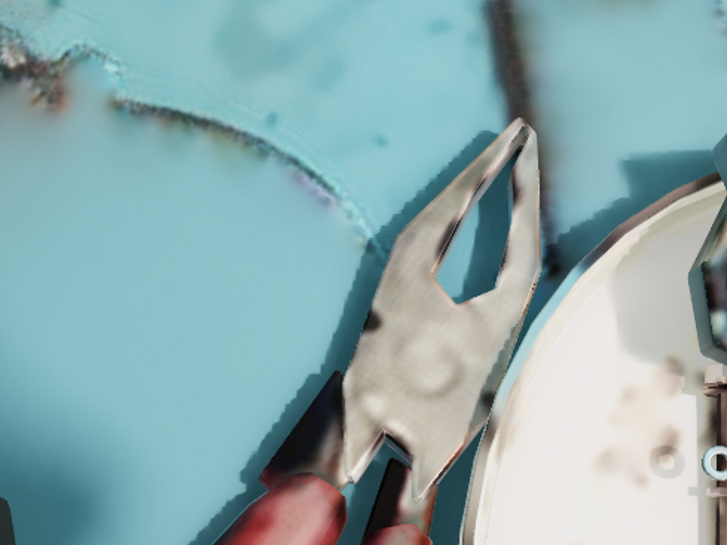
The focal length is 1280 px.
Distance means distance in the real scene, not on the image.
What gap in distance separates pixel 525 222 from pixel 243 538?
3.16 inches

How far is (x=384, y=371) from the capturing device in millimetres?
238

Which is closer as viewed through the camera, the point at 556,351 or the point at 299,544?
the point at 299,544

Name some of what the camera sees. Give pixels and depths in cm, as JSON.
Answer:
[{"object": "long bolt", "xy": [721, 383], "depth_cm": 23.7}, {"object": "red handled pliers", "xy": [430, 410], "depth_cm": 23.6}]

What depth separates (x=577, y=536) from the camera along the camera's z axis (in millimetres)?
238

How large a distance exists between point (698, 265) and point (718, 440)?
34 mm

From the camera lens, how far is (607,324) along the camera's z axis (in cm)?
25.0

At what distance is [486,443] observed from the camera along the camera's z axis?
0.749 ft

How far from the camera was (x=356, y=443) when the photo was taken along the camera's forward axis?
0.769 ft

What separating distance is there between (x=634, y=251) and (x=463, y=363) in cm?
4.3

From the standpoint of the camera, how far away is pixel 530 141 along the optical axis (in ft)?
0.823

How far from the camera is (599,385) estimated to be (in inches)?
9.69

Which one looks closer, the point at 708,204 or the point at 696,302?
the point at 696,302

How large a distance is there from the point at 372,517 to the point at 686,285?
7.8cm

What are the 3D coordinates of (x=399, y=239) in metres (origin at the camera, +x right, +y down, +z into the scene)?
(0.007, -0.006, 0.245)

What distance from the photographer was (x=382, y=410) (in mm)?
236

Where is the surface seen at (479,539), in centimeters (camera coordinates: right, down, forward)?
(2.1, 4.9, 23.4)
